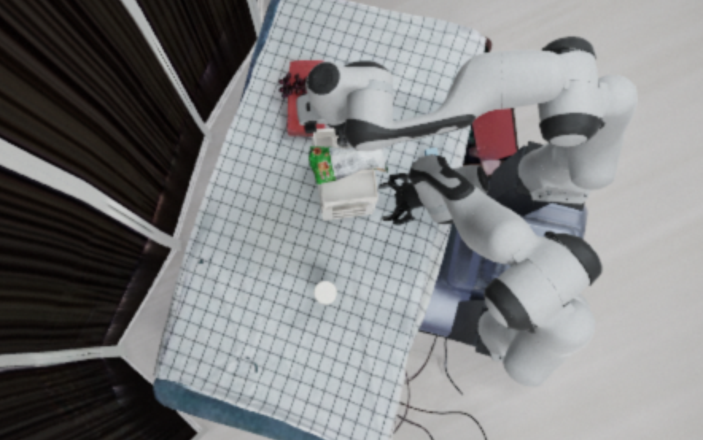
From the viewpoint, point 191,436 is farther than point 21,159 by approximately one hundred seven centimetres.
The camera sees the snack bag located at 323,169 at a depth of one hundred forty-five centimetres.
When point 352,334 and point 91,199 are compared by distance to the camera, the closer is point 91,199.
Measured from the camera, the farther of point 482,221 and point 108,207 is point 108,207.
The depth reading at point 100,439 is one hundred forty-nine centimetres.
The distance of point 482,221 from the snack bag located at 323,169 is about fifty centimetres.
